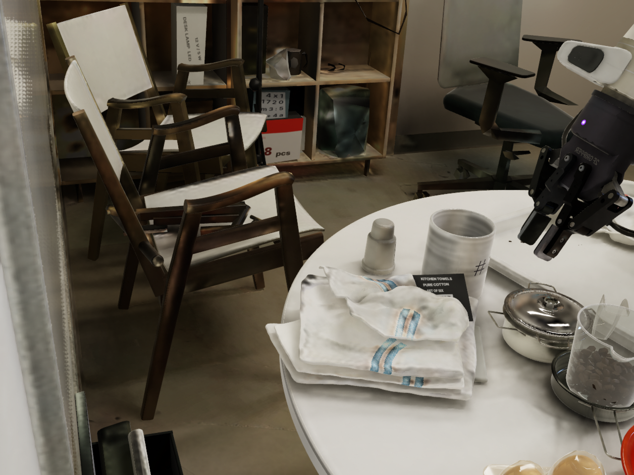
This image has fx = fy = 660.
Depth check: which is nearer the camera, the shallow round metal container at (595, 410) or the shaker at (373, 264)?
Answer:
the shallow round metal container
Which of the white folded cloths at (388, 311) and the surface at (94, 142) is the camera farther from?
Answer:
the surface at (94, 142)
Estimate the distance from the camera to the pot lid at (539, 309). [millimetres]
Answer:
740 mm
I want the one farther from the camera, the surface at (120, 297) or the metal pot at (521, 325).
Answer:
the surface at (120, 297)
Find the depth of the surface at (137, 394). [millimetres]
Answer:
1721 mm
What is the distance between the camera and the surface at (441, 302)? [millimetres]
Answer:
719 mm
